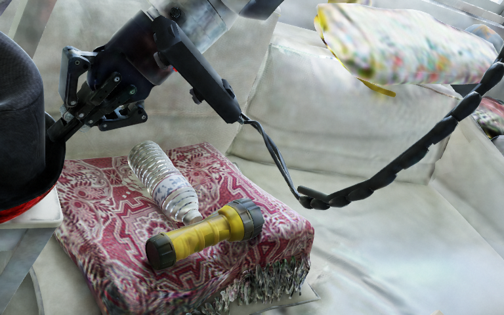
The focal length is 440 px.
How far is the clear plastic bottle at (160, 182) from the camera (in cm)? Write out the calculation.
Actual size ~ 6.7 cm
Edges: (148, 192), (177, 169)
Size in the image = sqrt((177 - 148)**2 + (192 - 169)**2) = 37 px
Distance from the camera = focal length * actual size / size in the image = 440 * 6.7 / 37 = 79.7 cm
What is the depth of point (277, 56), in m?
1.079
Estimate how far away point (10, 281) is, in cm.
55.3
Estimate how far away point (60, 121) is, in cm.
50.4
